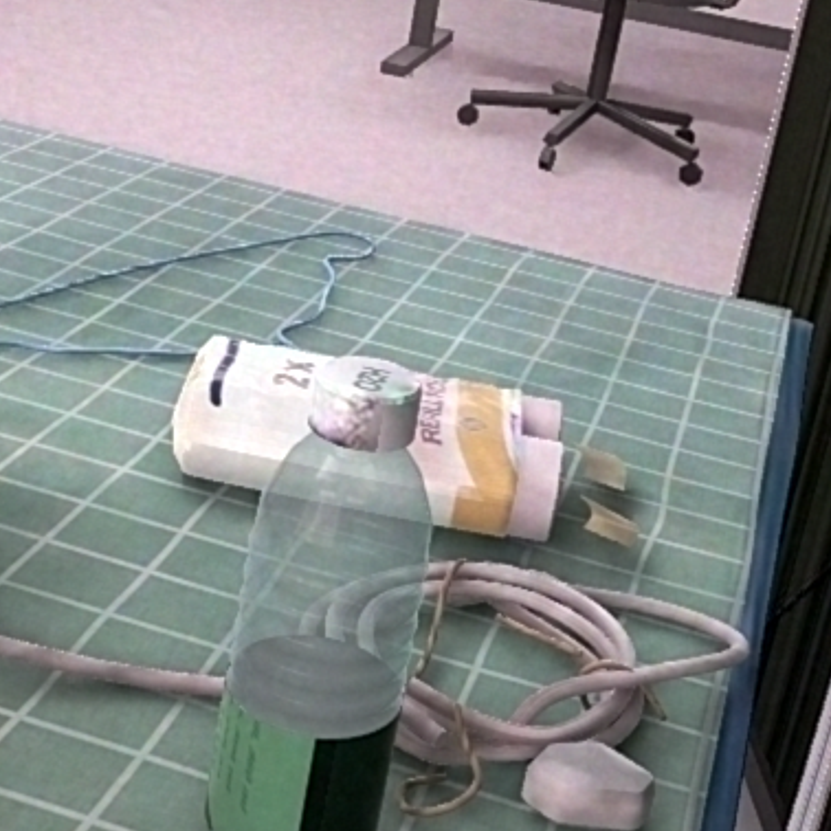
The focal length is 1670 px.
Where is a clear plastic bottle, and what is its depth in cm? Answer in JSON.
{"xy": [295, 687], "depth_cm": 50.7}
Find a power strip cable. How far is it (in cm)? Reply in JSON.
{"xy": [97, 671], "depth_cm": 61.3}
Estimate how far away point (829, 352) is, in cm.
156.0
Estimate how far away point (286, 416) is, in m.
0.760
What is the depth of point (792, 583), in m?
1.572
